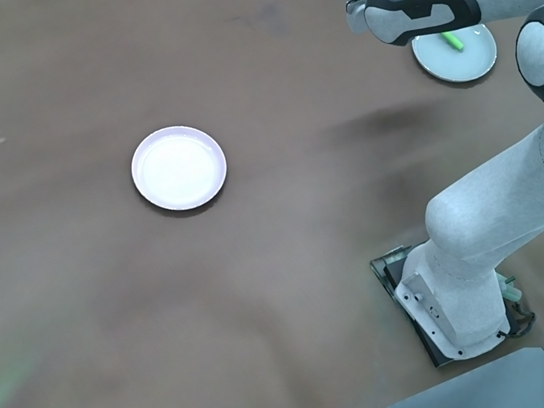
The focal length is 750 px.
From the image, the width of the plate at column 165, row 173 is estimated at 0.18 meters.
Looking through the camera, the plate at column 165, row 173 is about 1.47 meters away.
